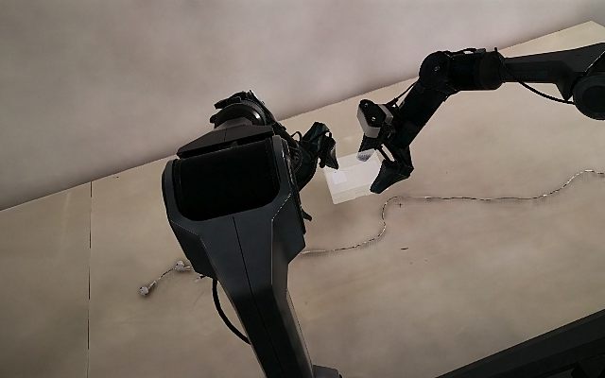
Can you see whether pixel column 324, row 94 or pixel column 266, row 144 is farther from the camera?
Pixel column 324, row 94.
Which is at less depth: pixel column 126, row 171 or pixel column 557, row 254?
Pixel column 557, row 254.
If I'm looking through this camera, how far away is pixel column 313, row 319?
73.9 centimeters.
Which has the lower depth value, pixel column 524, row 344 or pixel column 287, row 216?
Pixel column 287, row 216.
